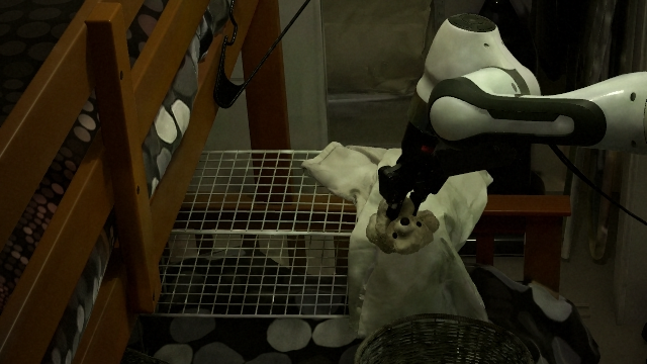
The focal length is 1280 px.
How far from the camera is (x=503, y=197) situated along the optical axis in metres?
2.637

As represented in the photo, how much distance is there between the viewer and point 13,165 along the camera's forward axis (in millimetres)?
1131

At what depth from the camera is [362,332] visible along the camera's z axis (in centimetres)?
217.1

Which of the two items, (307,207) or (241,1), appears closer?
(241,1)

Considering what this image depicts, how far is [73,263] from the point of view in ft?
4.273

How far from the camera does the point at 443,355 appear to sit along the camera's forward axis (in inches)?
83.68

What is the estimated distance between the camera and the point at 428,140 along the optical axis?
6.167ft

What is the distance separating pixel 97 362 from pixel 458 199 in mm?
1038

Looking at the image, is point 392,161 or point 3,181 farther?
point 392,161

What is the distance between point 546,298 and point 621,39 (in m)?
1.077

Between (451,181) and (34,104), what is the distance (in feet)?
4.031

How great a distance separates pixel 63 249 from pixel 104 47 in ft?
0.736

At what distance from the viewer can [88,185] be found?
4.428 ft

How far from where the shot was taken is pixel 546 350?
101.88 inches

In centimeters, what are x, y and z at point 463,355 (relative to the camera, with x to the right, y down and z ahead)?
(23.2, 28.7, 211.6)

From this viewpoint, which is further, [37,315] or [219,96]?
[219,96]

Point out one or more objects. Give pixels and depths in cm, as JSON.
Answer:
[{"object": "black clothes hanger", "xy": [224, 93], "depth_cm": 197.3}, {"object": "cream plush bear", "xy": [407, 233], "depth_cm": 195.5}, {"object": "wicker basket", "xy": [365, 353], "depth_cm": 203.8}]

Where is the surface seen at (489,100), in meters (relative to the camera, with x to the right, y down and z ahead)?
(0.219, -0.107, 1.682)
